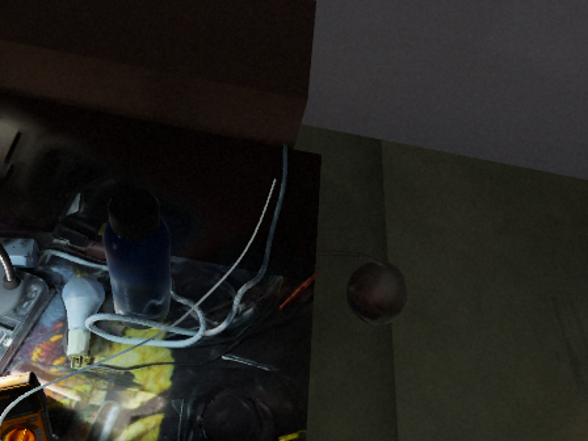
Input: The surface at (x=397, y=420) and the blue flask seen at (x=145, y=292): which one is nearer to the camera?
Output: The blue flask seen at (x=145, y=292)
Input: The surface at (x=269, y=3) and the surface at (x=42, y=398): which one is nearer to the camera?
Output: The surface at (x=42, y=398)
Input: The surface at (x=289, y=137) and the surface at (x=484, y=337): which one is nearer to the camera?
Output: The surface at (x=289, y=137)
